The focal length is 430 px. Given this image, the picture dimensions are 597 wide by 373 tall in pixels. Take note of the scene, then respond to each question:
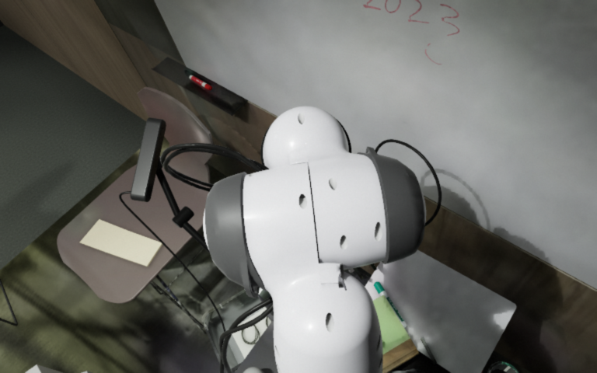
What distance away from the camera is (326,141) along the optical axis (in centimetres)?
45.5

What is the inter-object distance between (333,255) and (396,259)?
6.6 centimetres

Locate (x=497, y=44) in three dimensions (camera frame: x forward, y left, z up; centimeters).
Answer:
(68.9, -32.2, 23.0)

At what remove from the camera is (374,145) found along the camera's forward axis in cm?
115.5

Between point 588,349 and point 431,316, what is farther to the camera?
point 588,349

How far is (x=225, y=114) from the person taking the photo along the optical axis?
1.738 metres

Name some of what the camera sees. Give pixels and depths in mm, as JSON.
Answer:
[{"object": "chair", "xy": [82, 259], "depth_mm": 1369}, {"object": "paper", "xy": [110, 240], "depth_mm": 1384}]

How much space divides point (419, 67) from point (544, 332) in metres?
0.946

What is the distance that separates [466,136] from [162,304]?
1693 mm

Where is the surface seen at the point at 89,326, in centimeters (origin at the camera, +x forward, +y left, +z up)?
(206.2, 101.6, -68.0)

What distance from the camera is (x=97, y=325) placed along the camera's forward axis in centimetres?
205.7

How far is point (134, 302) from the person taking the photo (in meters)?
2.094

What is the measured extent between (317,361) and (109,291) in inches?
43.95

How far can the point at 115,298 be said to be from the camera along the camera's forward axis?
4.168ft

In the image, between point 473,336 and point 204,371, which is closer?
point 473,336

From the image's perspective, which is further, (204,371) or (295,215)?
(204,371)

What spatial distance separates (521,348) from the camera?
4.821 feet

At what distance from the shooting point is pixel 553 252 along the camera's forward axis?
0.976 metres
